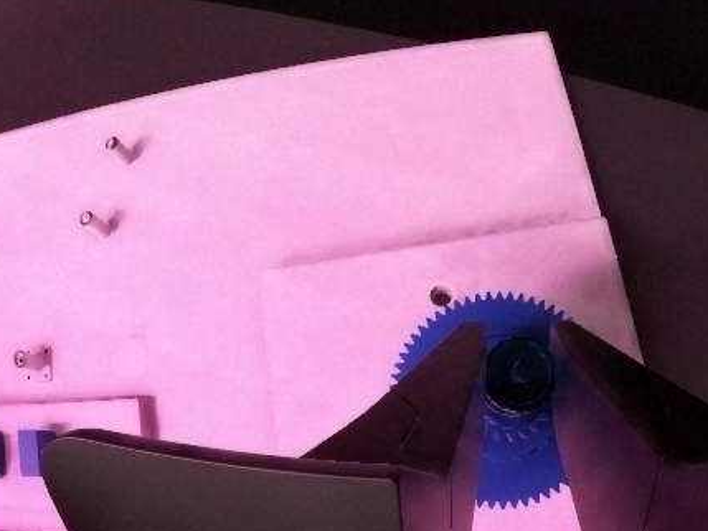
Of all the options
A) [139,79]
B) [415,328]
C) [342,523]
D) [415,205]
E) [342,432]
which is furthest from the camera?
[139,79]

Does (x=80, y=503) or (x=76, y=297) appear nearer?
(x=80, y=503)

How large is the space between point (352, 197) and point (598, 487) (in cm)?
21.1

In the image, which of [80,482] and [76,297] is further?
[76,297]

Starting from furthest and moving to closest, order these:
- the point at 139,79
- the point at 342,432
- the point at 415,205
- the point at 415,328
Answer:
the point at 139,79, the point at 415,205, the point at 415,328, the point at 342,432

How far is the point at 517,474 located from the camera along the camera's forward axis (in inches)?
5.93

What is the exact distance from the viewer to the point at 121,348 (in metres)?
0.27

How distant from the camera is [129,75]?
1.069ft

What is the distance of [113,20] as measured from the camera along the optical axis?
1.126 feet

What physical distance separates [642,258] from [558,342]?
7.12 inches

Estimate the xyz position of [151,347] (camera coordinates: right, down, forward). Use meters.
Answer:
(-0.096, 0.039, 0.268)

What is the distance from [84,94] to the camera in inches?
12.91

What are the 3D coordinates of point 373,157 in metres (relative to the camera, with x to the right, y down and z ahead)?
(0.009, -0.050, 0.275)

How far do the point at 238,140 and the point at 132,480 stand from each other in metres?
0.27

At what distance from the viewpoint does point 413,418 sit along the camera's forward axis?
2.65 inches

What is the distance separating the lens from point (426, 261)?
9.55 inches

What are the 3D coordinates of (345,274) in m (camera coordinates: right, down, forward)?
(-0.003, 0.004, 0.247)

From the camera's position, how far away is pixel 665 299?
9.38 inches

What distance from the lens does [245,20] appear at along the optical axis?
12.70 inches

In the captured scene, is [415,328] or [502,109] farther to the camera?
[502,109]

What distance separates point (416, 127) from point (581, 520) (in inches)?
8.75

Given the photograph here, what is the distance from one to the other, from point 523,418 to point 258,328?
157 millimetres

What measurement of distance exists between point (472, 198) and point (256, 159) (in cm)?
10.7
